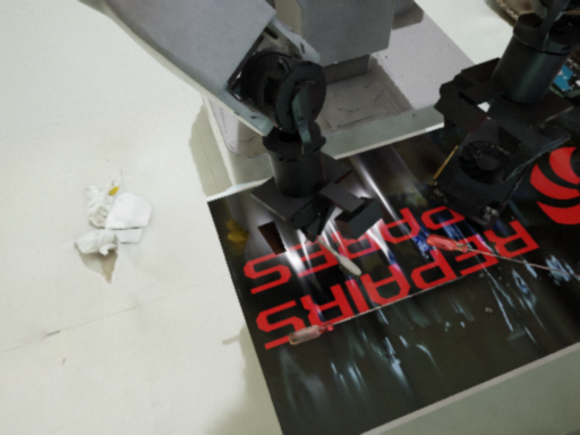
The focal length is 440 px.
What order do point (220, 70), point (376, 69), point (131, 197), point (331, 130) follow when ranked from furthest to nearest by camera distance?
point (131, 197) > point (376, 69) > point (331, 130) > point (220, 70)

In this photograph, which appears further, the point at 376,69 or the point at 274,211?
the point at 376,69

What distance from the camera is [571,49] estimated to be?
409 mm

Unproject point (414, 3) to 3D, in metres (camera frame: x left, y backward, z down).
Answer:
(-0.270, -0.956, -0.464)

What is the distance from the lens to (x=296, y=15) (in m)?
0.703

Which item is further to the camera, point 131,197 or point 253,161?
point 131,197

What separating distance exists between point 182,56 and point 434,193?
0.448m

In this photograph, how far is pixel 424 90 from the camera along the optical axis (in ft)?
2.626

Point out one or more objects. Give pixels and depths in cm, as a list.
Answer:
- clear handled screwdriver (317, 330): 55.3 cm
- red handled screwdriver (448, 245): 61.3 cm
- crumpled white tissue (97, 242): 91.5 cm
- yellow crumpled tape (232, 225): 66.1 cm

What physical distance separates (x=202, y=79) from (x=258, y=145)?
37.0 centimetres

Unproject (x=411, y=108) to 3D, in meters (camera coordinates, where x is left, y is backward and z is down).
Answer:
(-0.215, -0.778, -0.193)

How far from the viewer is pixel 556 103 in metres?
0.460

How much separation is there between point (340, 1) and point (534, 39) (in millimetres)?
356

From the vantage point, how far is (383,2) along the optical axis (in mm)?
706

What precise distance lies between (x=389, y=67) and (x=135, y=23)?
1.950 ft

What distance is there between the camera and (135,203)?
39.07 inches

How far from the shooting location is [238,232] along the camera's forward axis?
65.0 cm

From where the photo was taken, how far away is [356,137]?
77.6 centimetres
